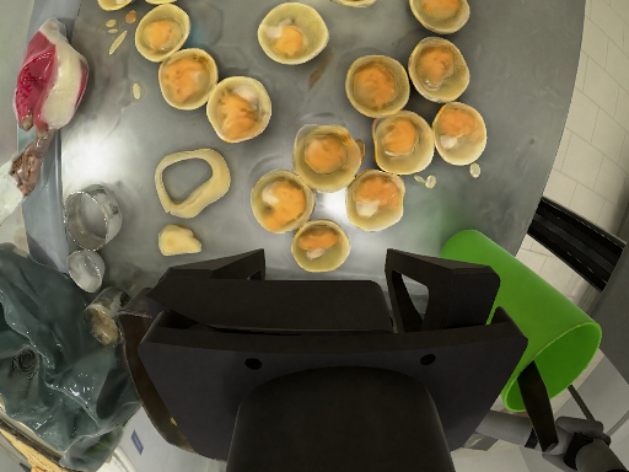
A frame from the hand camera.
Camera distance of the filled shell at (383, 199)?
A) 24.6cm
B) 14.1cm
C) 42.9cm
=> A
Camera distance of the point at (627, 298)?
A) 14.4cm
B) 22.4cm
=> B
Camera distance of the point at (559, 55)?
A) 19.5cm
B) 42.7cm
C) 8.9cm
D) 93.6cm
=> A
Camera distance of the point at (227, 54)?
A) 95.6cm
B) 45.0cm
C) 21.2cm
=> C
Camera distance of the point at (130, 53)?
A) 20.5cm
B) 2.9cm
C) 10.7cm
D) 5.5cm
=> A
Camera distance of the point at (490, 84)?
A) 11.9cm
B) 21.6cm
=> B
